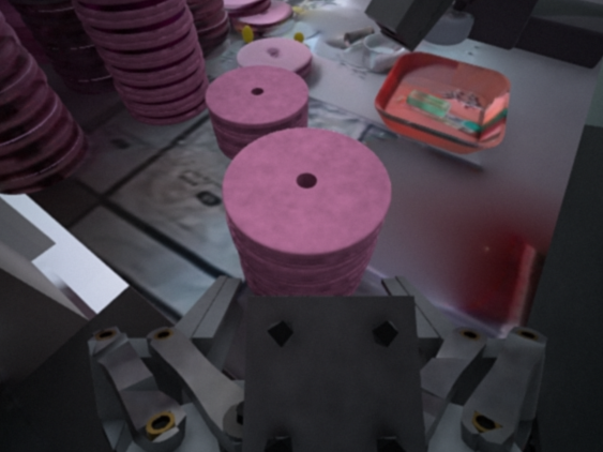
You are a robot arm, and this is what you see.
1. How far off is the orange tray at 464,81 from the pink spool at 46,129?
39.9 centimetres.
2. How far off is pixel 597,118 from the pink spools at 163,61?
168.4 centimetres.
3. How far off is pixel 397,106 from pixel 249,147?
21.3 centimetres.
4. How far off is pixel 224,412 from pixel 424,342?
7.5 centimetres.
5. How far off is pixel 302,336 from pixel 267,66?
29.0 centimetres.
6. Is the orange tray at 464,81 nearer to the camera than the pink spool at 46,129, or the other way round?
The pink spool.
7. Would you say pixel 424,342 lies more than 6 centimetres from where the camera is?
Yes.
